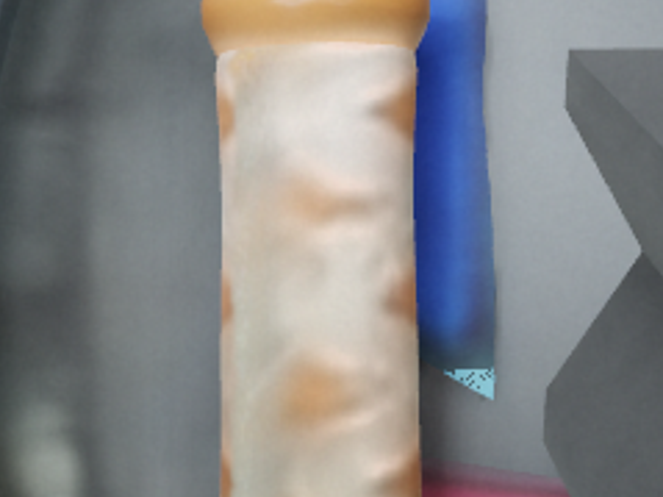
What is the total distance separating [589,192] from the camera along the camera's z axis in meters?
0.194

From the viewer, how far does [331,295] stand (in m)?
0.178

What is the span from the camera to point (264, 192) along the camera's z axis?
179 mm

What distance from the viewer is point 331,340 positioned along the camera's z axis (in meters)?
0.178

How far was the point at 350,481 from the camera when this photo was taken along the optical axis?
6.98 inches

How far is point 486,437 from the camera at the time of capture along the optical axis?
0.637 ft

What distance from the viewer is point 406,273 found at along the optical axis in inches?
7.18

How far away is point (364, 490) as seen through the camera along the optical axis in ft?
0.583

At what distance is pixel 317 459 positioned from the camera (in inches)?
6.97
